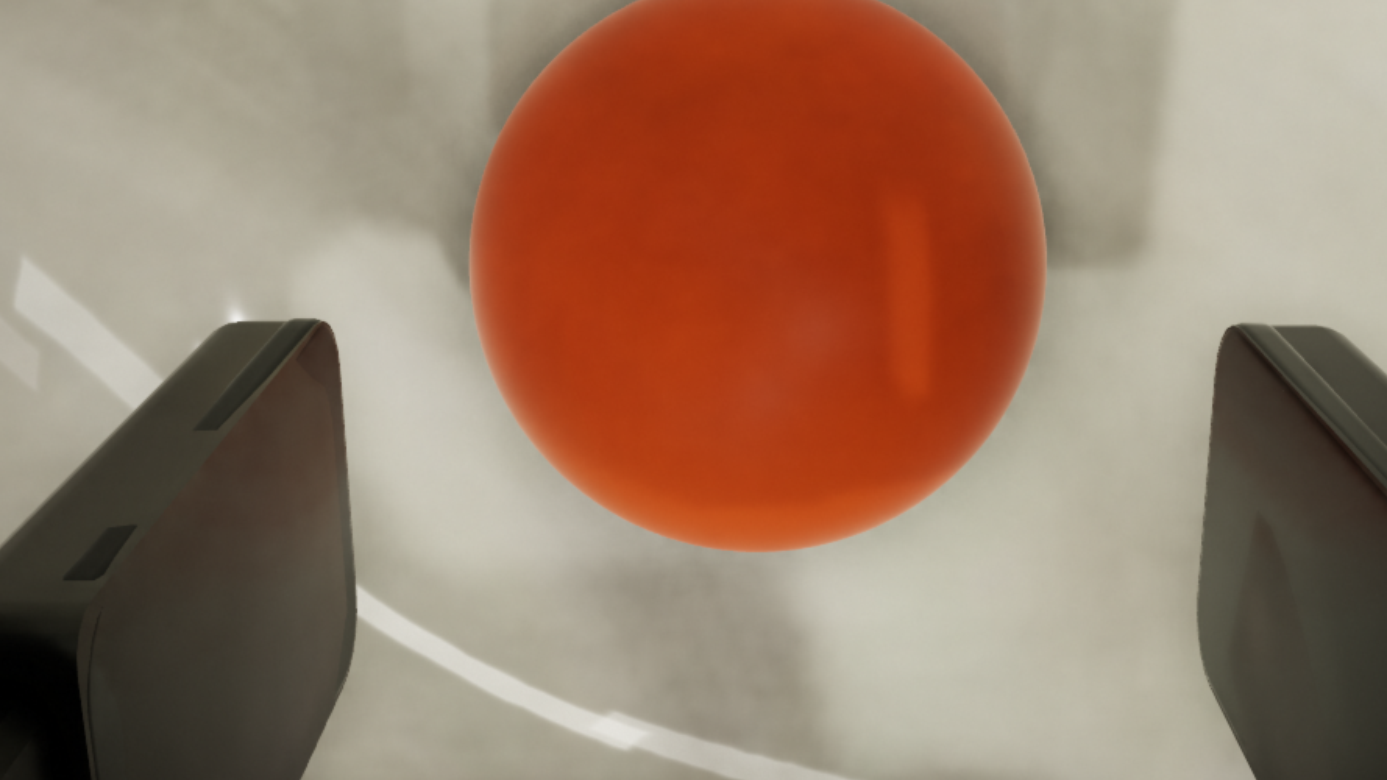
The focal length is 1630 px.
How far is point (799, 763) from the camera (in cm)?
14.0
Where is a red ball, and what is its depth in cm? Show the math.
Pixel: (860, 244)
Edges: (469, 262), (1046, 262)
Size in pixels = 1046 − 469 = 577 px
True size ≈ 3.7 cm
Depth = focal length × true size / size in pixels = 1630 × 3.7 / 577 = 10.5 cm
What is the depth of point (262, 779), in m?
0.080
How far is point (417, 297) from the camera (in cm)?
13.1
